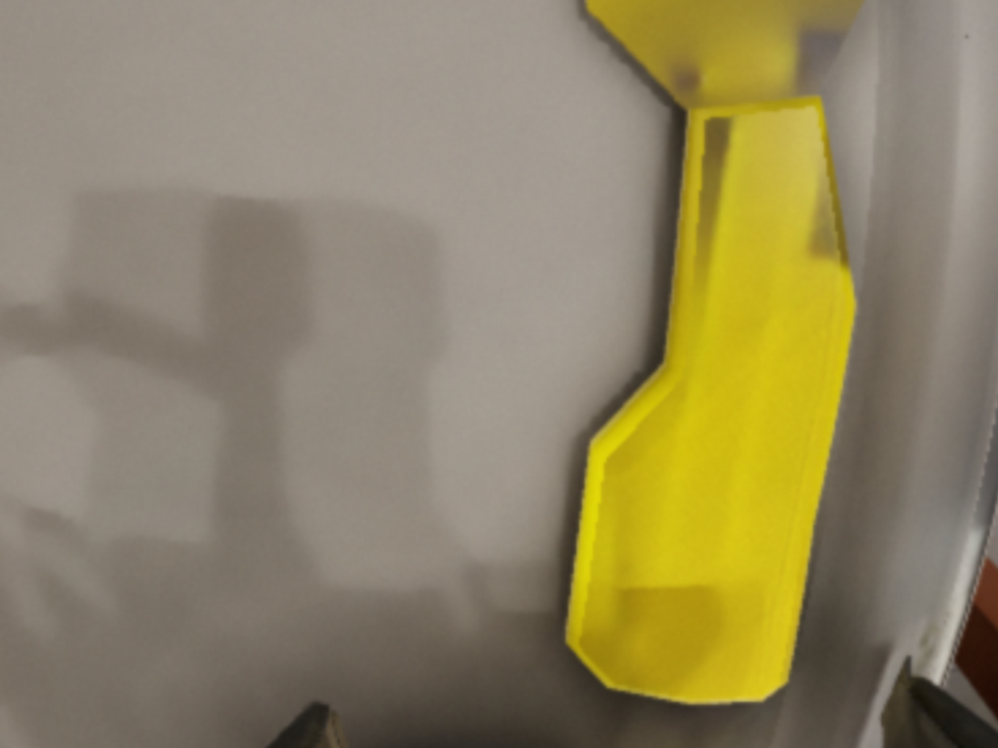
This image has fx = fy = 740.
- how should u move the fingers to reach point (803, 243) (side, height, depth)
(in inches) Number only. Use signs: + is right and down and forward.
= (+1, -2, +2)
- how far is the yellow spatula at (708, 534) away from the gripper tips
(in inches) Number only.
= 2
- Sideways move to line up with point (947, 550), please. (in inches) Number only. Count right as positive.
= +3
